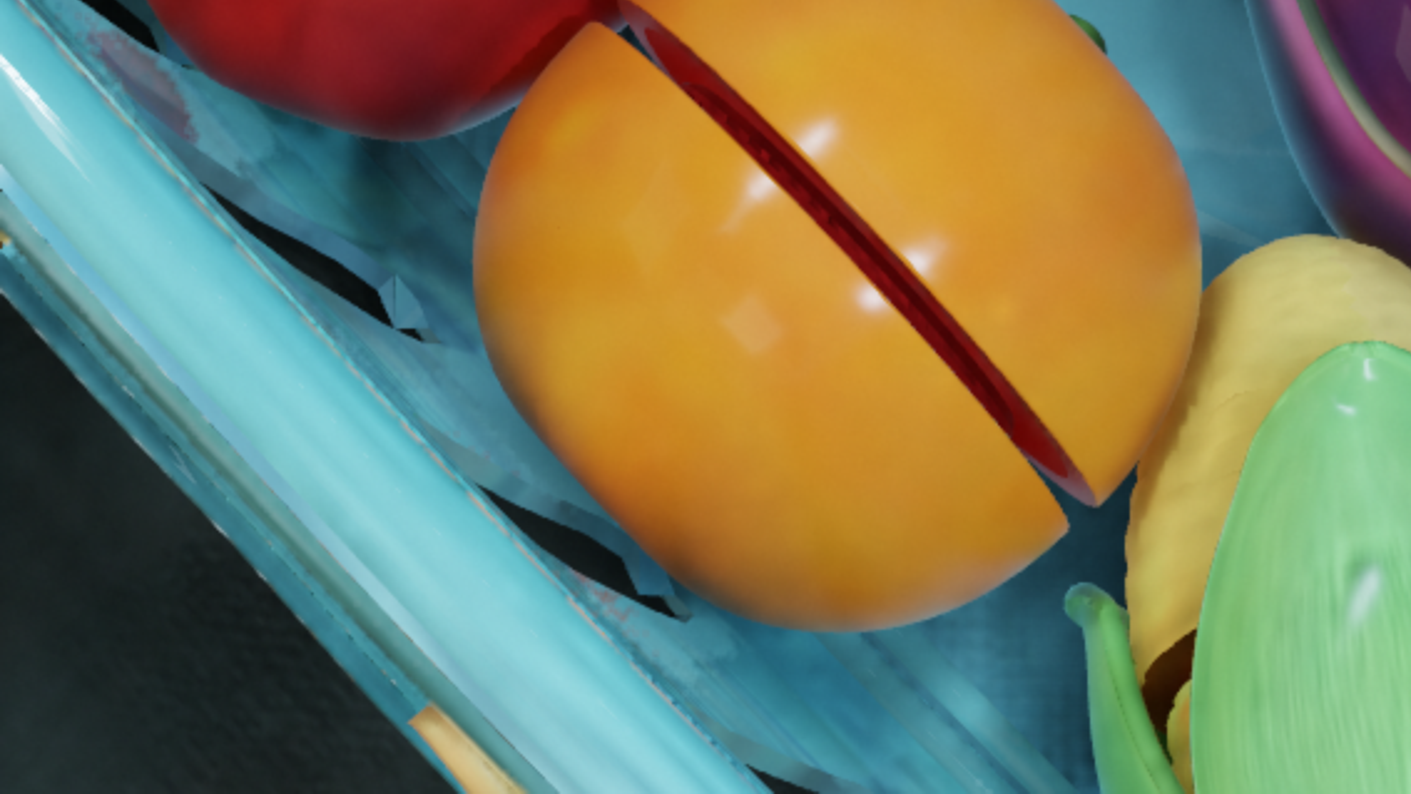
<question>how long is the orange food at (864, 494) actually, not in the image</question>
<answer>5.2 cm</answer>
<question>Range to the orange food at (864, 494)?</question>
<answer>50.5 cm</answer>
